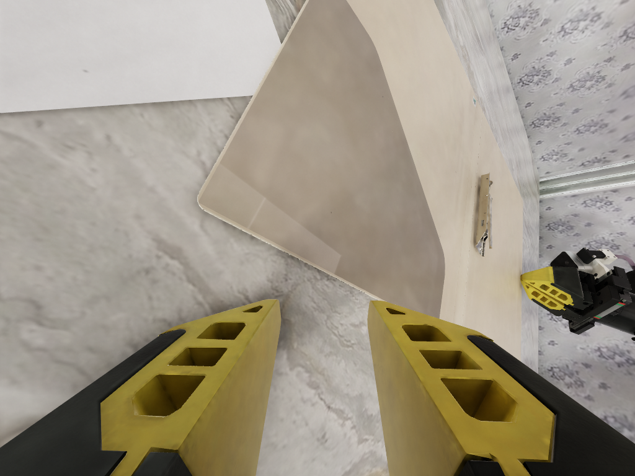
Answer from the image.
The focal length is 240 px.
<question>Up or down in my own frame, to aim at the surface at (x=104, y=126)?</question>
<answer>up</answer>
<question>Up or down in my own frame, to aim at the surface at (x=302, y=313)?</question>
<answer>down</answer>
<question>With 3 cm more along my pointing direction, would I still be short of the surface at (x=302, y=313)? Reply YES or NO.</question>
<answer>NO</answer>
